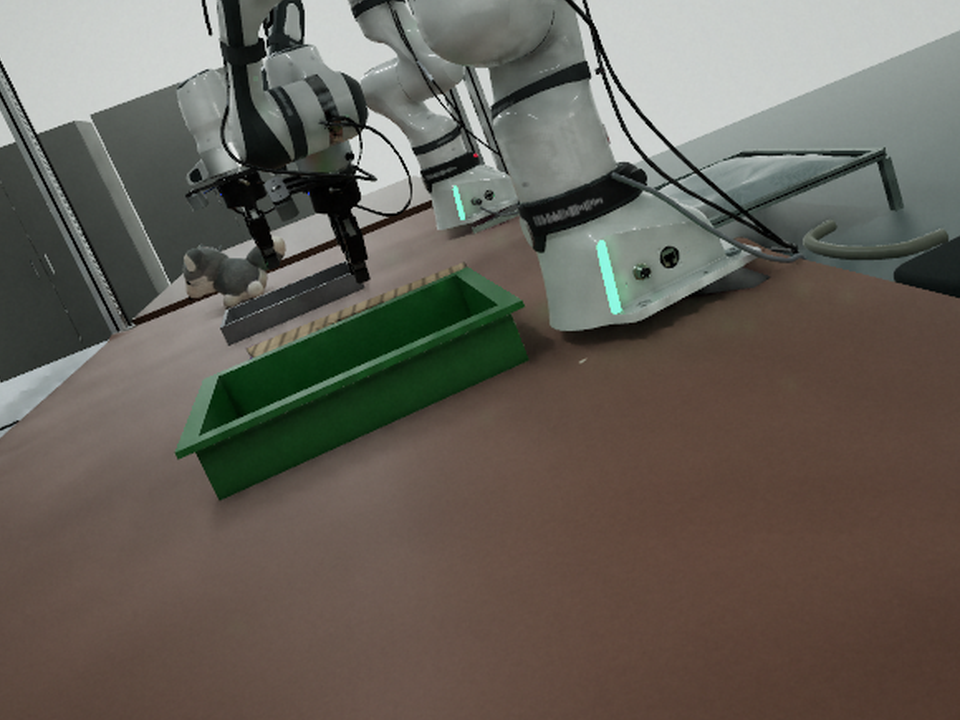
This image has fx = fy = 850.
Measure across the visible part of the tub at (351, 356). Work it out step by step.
Real span ≈ 37.4 cm
Edges: (175, 456), (522, 299)
Span in pixels = √((522 − 175)² + (456 − 299)²) = 381 px
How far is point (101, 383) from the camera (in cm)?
177.9
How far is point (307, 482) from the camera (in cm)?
81.8
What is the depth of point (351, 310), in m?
1.494
